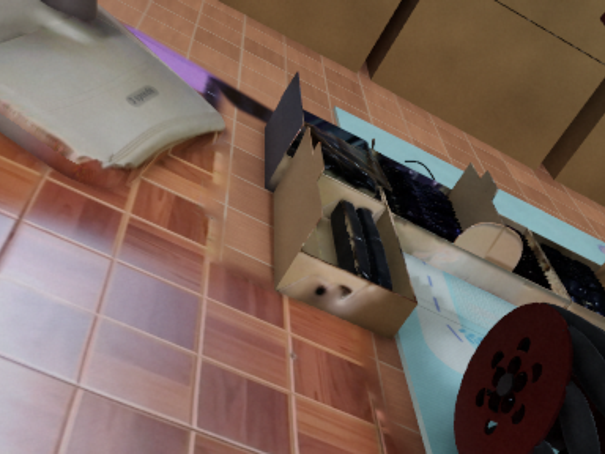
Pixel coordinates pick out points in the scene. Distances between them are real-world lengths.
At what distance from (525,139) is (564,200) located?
0.597ft

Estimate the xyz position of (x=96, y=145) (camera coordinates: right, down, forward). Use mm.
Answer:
(-229, -91, 942)

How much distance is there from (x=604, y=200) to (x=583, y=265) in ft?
2.493

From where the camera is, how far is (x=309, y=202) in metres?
0.987

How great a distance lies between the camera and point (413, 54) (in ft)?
6.567

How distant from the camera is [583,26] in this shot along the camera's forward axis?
1.976 m

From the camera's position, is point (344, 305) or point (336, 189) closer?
point (344, 305)

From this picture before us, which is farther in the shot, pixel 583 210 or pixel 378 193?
pixel 583 210

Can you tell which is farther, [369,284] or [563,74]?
[563,74]

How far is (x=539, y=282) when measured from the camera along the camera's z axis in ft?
4.251

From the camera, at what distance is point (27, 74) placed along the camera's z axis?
967mm

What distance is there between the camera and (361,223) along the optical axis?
1162 millimetres

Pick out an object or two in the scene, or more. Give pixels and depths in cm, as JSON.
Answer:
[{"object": "cardboard box", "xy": [319, 270], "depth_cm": 95.7}]

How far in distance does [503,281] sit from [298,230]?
425 millimetres

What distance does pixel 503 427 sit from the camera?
0.775 meters

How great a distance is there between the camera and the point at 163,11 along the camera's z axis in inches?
64.23

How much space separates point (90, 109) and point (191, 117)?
20.2 centimetres

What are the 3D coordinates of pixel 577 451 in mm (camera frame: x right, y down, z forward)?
(234, 191, 729)
